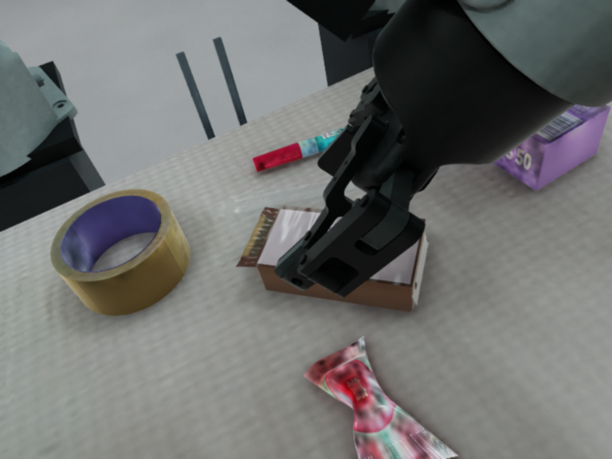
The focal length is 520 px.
Q: To grasp the tan tape roll, what opening width is needed?
A: 8.6 cm.
Q: What depth would a depth sensor at the camera report for the red candy packet?
A: 28.2 cm.
